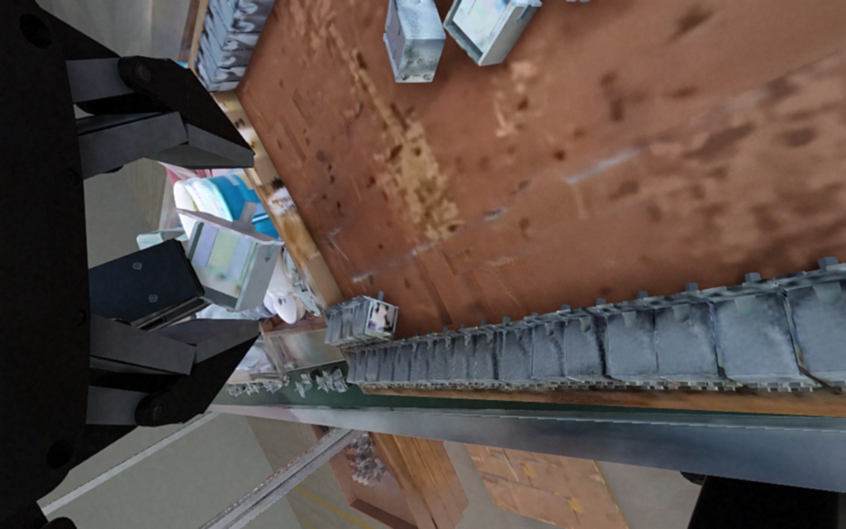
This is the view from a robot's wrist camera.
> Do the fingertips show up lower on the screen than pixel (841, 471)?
no
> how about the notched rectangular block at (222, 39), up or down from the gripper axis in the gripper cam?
up
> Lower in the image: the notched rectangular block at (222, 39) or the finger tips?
the finger tips
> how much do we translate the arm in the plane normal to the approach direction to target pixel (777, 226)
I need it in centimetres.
right by 22.2 cm, then up by 0.8 cm
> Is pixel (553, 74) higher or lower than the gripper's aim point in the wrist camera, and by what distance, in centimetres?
up by 8.5 cm
